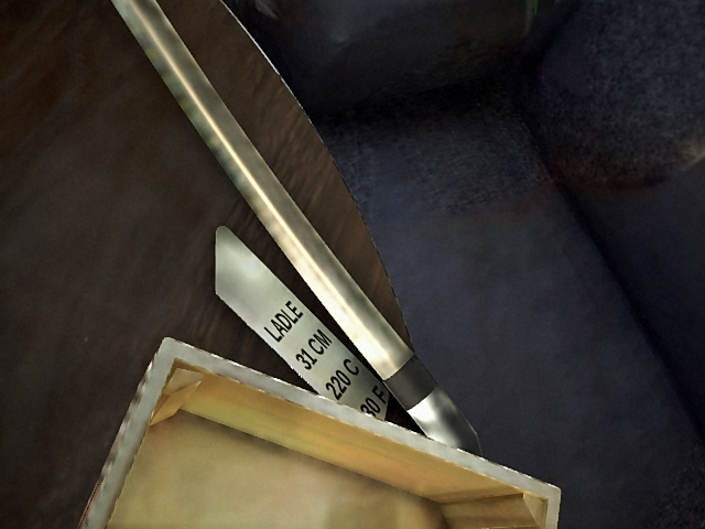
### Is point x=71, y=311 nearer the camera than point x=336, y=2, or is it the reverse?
That would be point x=71, y=311.

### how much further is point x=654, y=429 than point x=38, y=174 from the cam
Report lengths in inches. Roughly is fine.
Approximately 35 inches.

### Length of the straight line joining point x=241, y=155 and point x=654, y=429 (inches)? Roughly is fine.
Straight line: 43 inches.

